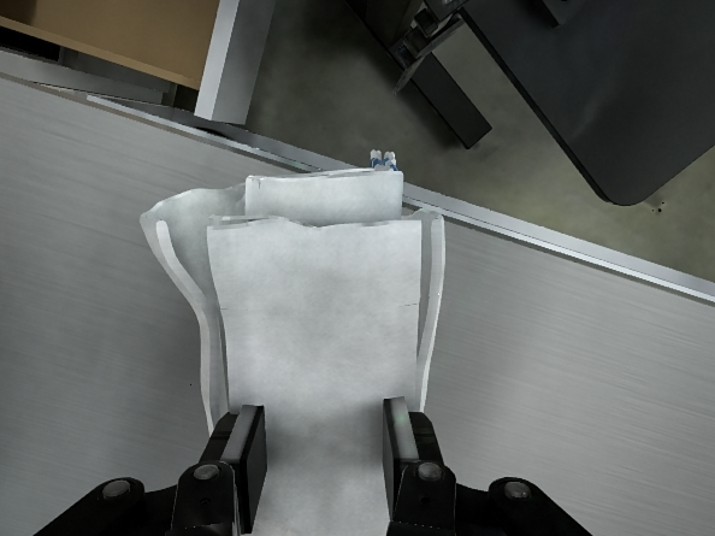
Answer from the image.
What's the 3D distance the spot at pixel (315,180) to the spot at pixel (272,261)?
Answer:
The estimated distance from the spot at pixel (272,261) to the spot at pixel (315,180) is 3.1 cm.
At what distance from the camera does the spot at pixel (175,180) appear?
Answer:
The distance from the camera to the spot at pixel (175,180) is 33.9 cm.
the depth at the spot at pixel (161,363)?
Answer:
The camera sees the spot at pixel (161,363) at a depth of 37.0 cm.
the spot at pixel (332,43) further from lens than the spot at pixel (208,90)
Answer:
yes
